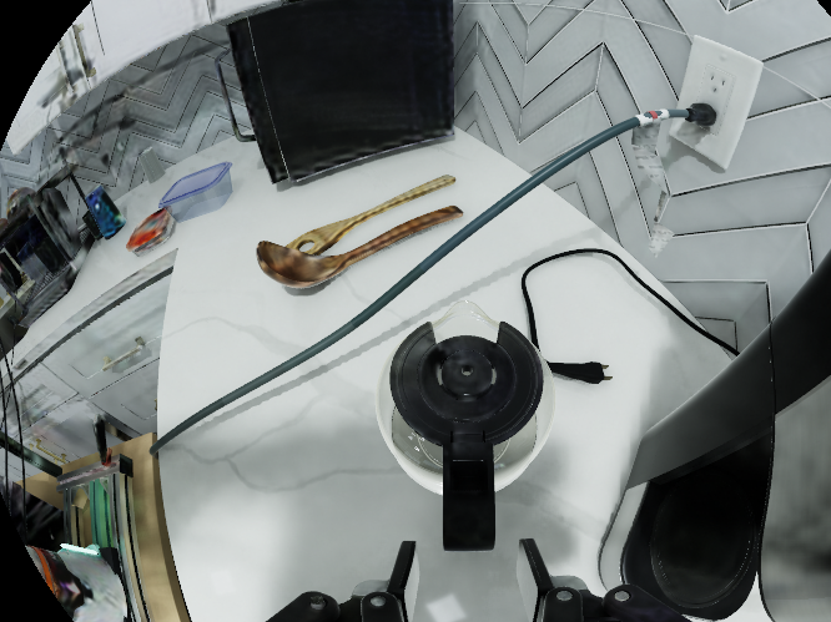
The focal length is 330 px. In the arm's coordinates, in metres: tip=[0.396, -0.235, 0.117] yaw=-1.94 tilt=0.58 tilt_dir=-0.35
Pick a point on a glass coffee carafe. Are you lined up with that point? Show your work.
Glass coffee carafe: at (433, 411)
Where the gripper would land: (465, 551)
Gap right in the image ≈ -0.018 m
Gap up in the image ≈ 0.080 m
Image right, in the arm's axes = (cos(yaw), sin(yaw)) = (cos(-1.94), sin(-1.94)) = (-0.361, -0.933)
Image up, in the arm's axes = (-sin(yaw), cos(yaw)) = (0.933, -0.361)
Move = gap right × image right + gap up × image up = -0.018 × (-0.361, -0.933) + 0.080 × (0.933, -0.361) = (0.081, -0.012) m
Goal = tip + move = (0.396, -0.235) + (0.081, -0.012) = (0.477, -0.247) m
Length of the move = √(0.081² + (-0.012)²) = 0.082 m
Lined up (within 0.02 m)? 0.082 ≥ 0.02, so no
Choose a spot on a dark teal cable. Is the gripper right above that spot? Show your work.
Dark teal cable: at (648, 137)
Where the gripper would land: (465, 551)
Gap right in the image ≈ 0.157 m
Gap up in the image ≈ 0.262 m
Image right, in the arm's axes = (cos(yaw), sin(yaw)) = (cos(-1.94), sin(-1.94)) = (-0.361, -0.933)
Image up, in the arm's axes = (-sin(yaw), cos(yaw)) = (0.933, -0.361)
Move = gap right × image right + gap up × image up = 0.157 × (-0.361, -0.933) + 0.262 × (0.933, -0.361) = (0.188, -0.241) m
Goal = tip + move = (0.396, -0.235) + (0.188, -0.241) = (0.584, -0.476) m
Length of the move = √(0.188² + (-0.241)²) = 0.306 m
Lined up (within 0.02 m)? 0.306 ≥ 0.02, so no
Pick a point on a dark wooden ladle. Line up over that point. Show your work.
Dark wooden ladle: at (308, 273)
Where the gripper would land: (465, 551)
Gap right in the image ≈ -0.184 m
Gap up in the image ≈ 0.284 m
Image right, in the arm's axes = (cos(yaw), sin(yaw)) = (cos(-1.94), sin(-1.94)) = (-0.361, -0.933)
Image up, in the arm's axes = (-sin(yaw), cos(yaw)) = (0.933, -0.361)
Move = gap right × image right + gap up × image up = -0.184 × (-0.361, -0.933) + 0.284 × (0.933, -0.361) = (0.331, 0.069) m
Goal = tip + move = (0.396, -0.235) + (0.331, 0.069) = (0.727, -0.166) m
Length of the move = √(0.331² + 0.069²) = 0.338 m
Already lined up (within 0.02 m)? 0.338 ≥ 0.02, so no
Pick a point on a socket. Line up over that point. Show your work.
Socket: at (711, 72)
Where the gripper would land: (465, 551)
Gap right in the image ≈ 0.240 m
Gap up in the image ≈ 0.308 m
Image right, in the arm's axes = (cos(yaw), sin(yaw)) = (cos(-1.94), sin(-1.94)) = (-0.361, -0.933)
Image up, in the arm's axes = (-sin(yaw), cos(yaw)) = (0.933, -0.361)
Move = gap right × image right + gap up × image up = 0.240 × (-0.361, -0.933) + 0.308 × (0.933, -0.361) = (0.201, -0.335) m
Goal = tip + move = (0.396, -0.235) + (0.201, -0.335) = (0.597, -0.570) m
Length of the move = √(0.201² + (-0.335)²) = 0.391 m
Already lined up (within 0.02 m)? 0.391 ≥ 0.02, so no
